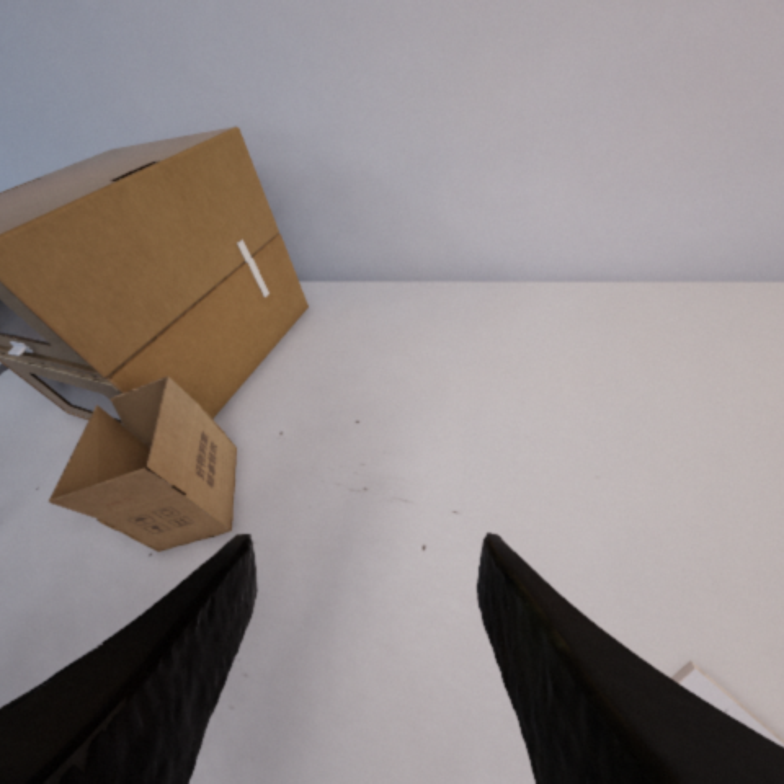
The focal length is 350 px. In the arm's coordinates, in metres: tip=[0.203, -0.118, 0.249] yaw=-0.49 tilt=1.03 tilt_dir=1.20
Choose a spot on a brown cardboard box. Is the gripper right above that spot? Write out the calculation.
Brown cardboard box: at (80, 270)
Spot straight below the gripper: (428, 655)
Error right in the image ≈ -0.281 m
Error up in the image ≈ 0.273 m
Image right, in the arm's axes = (cos(yaw), sin(yaw)) = (cos(-0.49), sin(-0.49)) = (0.882, -0.471)
Image up, in the arm's axes = (-sin(yaw), cos(yaw)) = (0.471, 0.882)
Move = error right * image right + error up * image up = -0.281 * (0.882, -0.471) + 0.273 * (0.471, 0.882) = (-0.119, 0.373) m
Target = tip + move = (0.203, -0.118) + (-0.119, 0.373) = (0.084, 0.255) m
Length of the move = sqrt((-0.119)^2 + 0.373^2) = 0.392 m
Lined up (within 0.02 m)? 0.392 >= 0.02, so no
